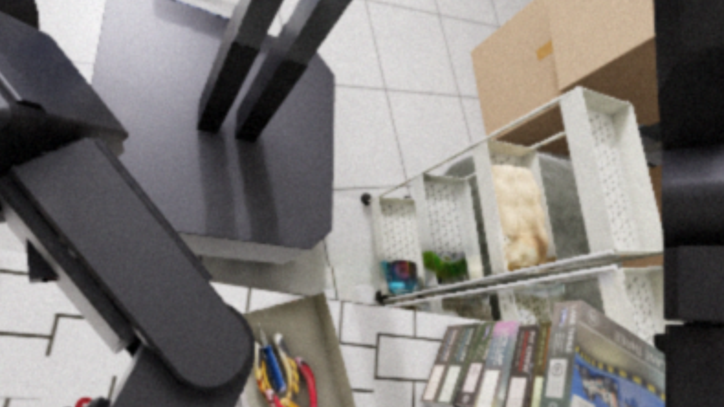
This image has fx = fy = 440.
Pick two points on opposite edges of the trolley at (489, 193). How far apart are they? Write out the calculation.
Real size ≈ 76.6 cm
Opposite edges: (372, 214), (646, 166)
Size in the image = √((646 − 372)² + (214 − 166)²) = 278 px
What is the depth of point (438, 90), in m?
1.893
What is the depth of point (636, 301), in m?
0.900
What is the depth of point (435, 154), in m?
1.797
